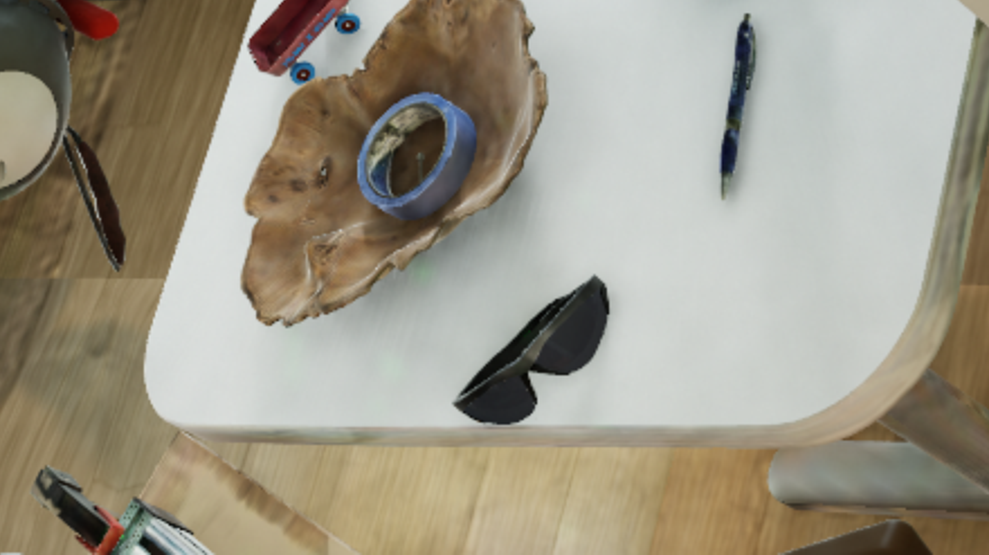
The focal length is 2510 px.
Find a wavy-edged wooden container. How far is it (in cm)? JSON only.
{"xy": [322, 268], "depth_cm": 188.1}
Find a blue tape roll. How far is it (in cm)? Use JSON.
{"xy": [455, 126], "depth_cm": 185.4}
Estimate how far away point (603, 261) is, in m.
1.735
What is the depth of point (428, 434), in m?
1.800
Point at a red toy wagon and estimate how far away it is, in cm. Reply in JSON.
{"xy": [270, 55], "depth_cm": 208.9}
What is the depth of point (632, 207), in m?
1.738
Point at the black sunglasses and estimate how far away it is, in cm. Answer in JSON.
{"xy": [574, 335], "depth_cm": 168.8}
